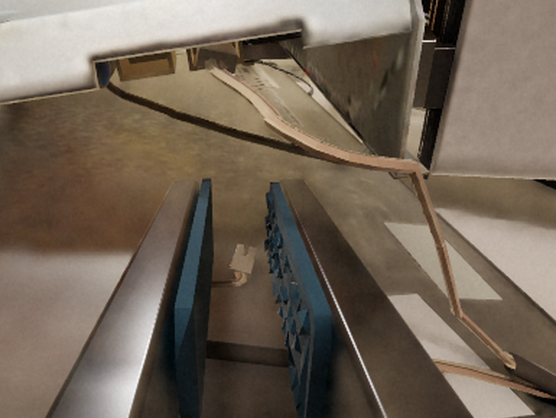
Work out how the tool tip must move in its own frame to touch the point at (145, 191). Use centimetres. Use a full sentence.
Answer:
Measured from the fingertips in the gripper's frame, the point at (145, 191) lies 3.4 cm to the left, 1.1 cm down and 5.5 cm forward.
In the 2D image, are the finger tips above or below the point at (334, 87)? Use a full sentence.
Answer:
In the 2D image, the finger tips are below the point at (334, 87).
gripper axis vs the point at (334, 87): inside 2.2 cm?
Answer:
No.
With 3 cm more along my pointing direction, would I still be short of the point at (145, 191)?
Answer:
Yes.
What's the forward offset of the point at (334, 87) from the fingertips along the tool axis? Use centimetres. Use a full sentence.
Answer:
Along where the gripper points, the separation between its tips and the point at (334, 87) is 1.9 cm.
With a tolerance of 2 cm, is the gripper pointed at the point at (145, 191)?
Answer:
No.
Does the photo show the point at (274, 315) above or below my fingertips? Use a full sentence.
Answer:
The point at (274, 315) appears below the fingertips in the photo.
